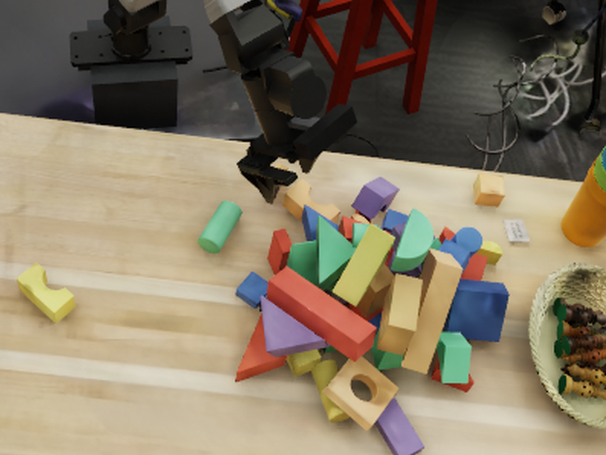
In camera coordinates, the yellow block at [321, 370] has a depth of 1.3 meters.
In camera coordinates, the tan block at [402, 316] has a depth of 1.2 meters.
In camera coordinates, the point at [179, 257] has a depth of 1.4 meters.
